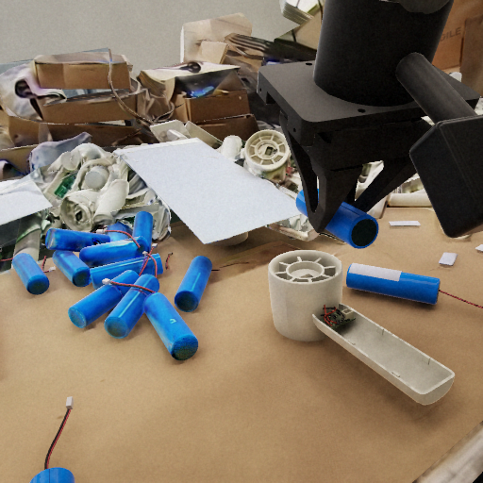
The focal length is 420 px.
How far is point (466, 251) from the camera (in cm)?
43.3
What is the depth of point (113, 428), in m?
0.258
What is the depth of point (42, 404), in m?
0.282
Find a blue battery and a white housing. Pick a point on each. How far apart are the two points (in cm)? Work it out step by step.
Blue battery: pixel (356, 225), depth ≈ 25.3 cm
White housing: pixel (309, 311), depth ≈ 30.4 cm
Difference across the image ≈ 6.3 cm
Depth difference = 30.4 - 25.3 = 5.1 cm
Distance = √(difference across the image² + depth difference²) = √(6.3² + 5.1²) = 8.1 cm
